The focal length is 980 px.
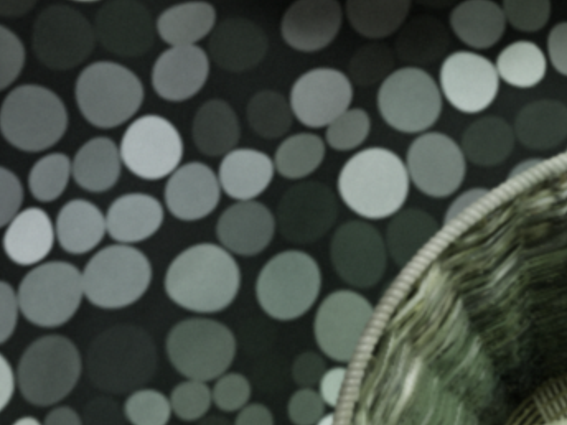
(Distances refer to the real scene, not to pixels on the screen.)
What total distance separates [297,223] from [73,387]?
6.98 inches

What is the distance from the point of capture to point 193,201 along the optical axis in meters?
0.70

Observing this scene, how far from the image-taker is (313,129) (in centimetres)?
69.7

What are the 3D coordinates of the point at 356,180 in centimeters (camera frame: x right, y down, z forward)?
(4.9, -2.1, 65.6)

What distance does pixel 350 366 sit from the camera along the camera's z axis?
36.7 cm

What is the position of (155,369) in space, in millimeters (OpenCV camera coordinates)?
(-81, 101, 642)

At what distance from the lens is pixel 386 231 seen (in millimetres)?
646

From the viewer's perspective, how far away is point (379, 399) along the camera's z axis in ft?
1.28

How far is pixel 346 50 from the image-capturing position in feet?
2.31

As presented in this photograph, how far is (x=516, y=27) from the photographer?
0.68 meters

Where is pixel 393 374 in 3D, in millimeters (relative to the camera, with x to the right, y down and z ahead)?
(44, 66, 393)

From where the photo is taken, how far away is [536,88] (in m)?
0.66

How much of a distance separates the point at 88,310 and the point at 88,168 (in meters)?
0.10

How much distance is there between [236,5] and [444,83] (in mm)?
164

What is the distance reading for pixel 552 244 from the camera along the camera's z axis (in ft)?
1.40
